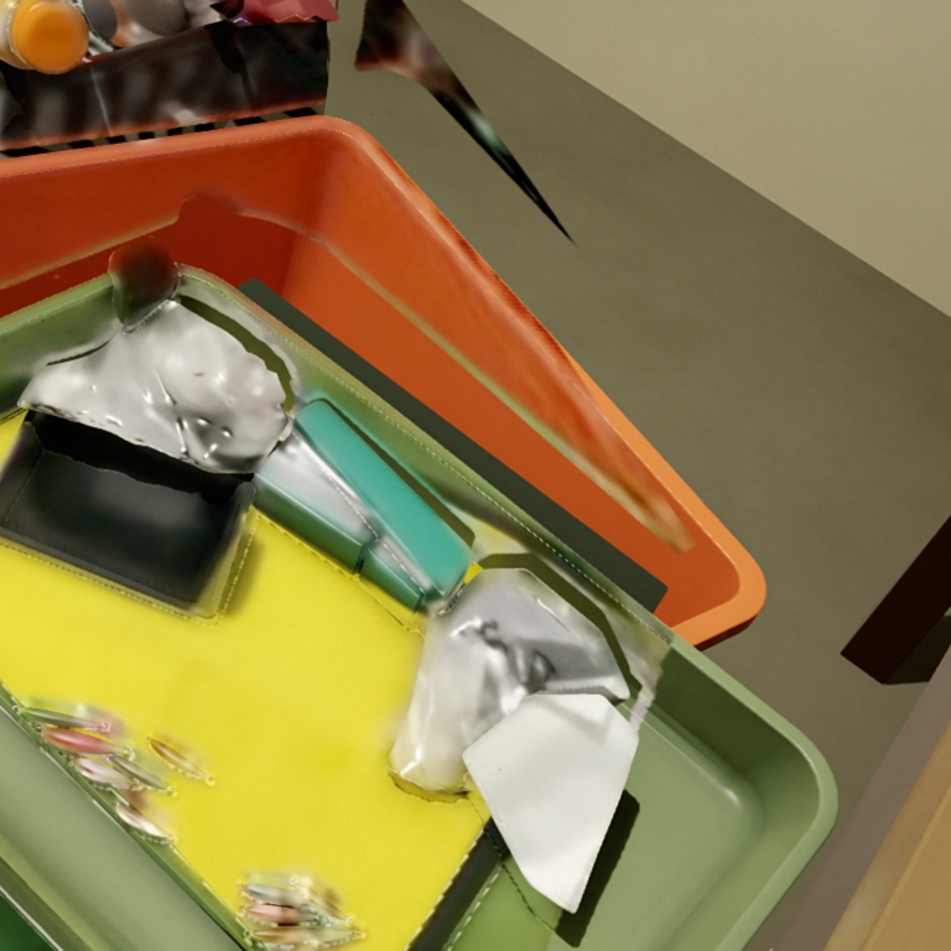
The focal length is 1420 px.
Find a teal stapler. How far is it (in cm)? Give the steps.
Location: (332, 466)
Opposite edges: (329, 560), (401, 478)
Apparent size = sqrt((401 - 329)**2 + (560 - 478)**2) = 109 px
Actual size ~ 4.6 cm
Distance = focal length * actual size / apparent size = 1420 * 4.6 / 109 = 59.9 cm
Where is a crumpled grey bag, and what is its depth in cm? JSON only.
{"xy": [155, 385], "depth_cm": 59.3}
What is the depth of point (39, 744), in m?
0.520
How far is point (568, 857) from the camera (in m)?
0.515
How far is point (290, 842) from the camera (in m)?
0.514
